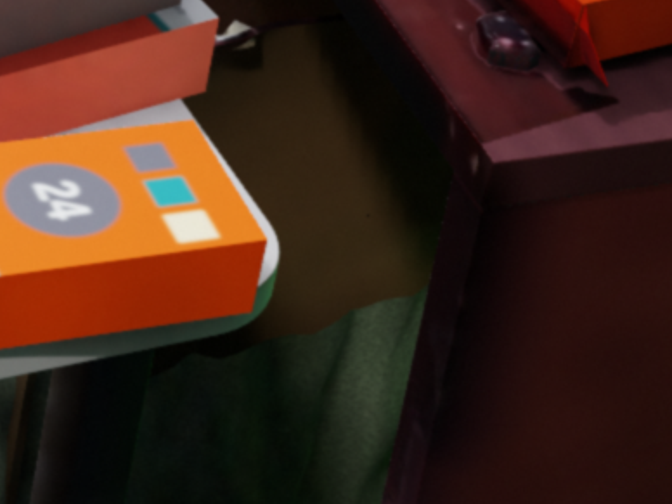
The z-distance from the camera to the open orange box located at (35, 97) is 1.56 m.
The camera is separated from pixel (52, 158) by 1.50 m.
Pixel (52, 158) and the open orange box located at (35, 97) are 0.07 m apart.
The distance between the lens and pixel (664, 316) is 1.84 m.
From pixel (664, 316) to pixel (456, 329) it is 0.14 m.
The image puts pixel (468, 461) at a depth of 1.85 m.
